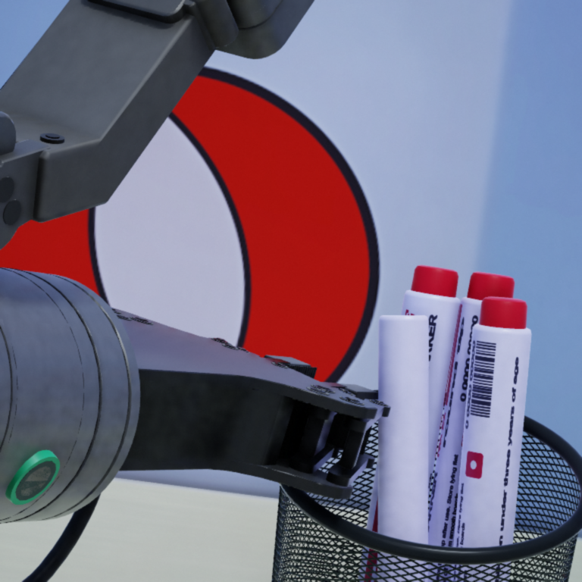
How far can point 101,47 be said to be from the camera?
429 millimetres

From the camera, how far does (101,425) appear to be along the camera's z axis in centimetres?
42.7

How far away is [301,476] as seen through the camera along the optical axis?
501 millimetres

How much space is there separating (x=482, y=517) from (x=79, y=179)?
199 mm

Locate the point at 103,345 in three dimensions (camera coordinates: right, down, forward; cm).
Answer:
(-4.1, 1.2, 43.1)

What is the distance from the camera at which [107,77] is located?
42.3 centimetres

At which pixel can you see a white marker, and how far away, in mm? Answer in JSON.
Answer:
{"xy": [393, 361], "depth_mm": 562}

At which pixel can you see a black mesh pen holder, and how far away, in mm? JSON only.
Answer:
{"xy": [326, 520], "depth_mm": 524}

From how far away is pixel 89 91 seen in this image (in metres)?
0.422

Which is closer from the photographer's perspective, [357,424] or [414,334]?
[357,424]

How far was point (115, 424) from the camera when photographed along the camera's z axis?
432 millimetres

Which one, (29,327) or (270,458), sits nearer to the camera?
(29,327)

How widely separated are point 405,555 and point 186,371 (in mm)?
89

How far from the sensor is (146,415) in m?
0.456

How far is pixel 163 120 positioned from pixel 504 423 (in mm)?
173

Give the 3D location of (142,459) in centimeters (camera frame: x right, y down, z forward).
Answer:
(-3.5, 4.0, 46.0)

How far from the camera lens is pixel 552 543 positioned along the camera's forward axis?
52.5cm

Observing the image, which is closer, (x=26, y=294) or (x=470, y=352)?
(x=26, y=294)

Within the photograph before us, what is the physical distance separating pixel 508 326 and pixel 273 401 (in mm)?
91
